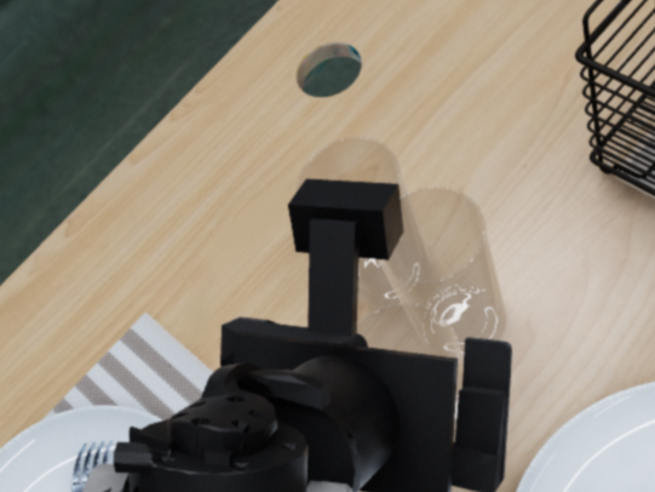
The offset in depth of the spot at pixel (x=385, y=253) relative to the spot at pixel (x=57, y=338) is -13 inches.
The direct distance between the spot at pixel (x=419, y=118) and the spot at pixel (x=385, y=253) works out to 13 inches.
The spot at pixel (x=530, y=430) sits 26 inches from the camera.
